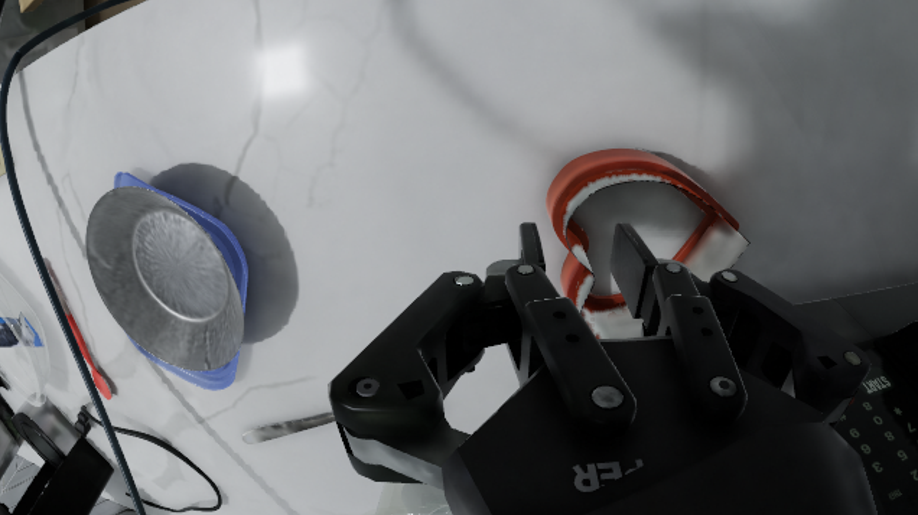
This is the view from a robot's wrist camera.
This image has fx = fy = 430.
Relative to where the hand is now, is the round grey metal pan @ [152, 302] left or right? Answer: Confirmed: left.
Distance between end-effector fingertips and the surface at [614, 126] in cm? Answer: About 8.0 cm from the surface at [614, 126].
How far to the left or right of where the gripper is pointing is the surface at [406, 175] in cm? Answer: Roughly 7.7 cm to the left for the surface at [406, 175].
How far above or below the gripper's pointing line does the surface at [406, 175] sit in the in-hand camera in cm? Answer: Looks like 1.0 cm up.
How much should the hand move up or down, in its own frame, to line up with the round grey metal pan @ [152, 302] in cm? Answer: It's 6.6 cm down.
